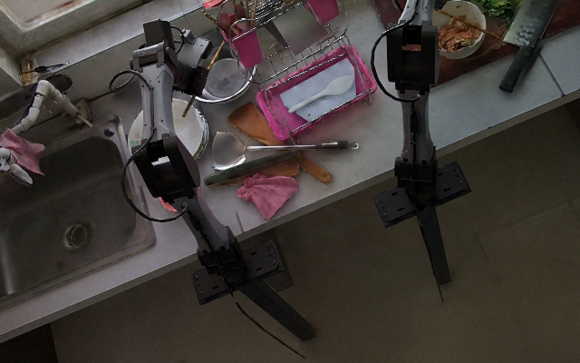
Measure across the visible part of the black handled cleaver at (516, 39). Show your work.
Actual span ≈ 7.2 cm
Endpoints: (506, 34), (533, 47)
Span in pixels = √((533 - 506)² + (47 - 34)²) = 30 px
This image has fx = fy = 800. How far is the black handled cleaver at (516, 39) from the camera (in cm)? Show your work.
Distance = focal length · actual span / span in pixels = 800 · 7.2 / 30 = 192.0 cm
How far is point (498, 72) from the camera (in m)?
1.88
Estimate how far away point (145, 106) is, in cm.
154.3
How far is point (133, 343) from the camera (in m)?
2.67
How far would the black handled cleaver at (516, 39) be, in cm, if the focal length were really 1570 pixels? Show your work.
Distance = focal length · actual span / span in pixels = 1570 · 7.2 / 30 = 376.8 cm
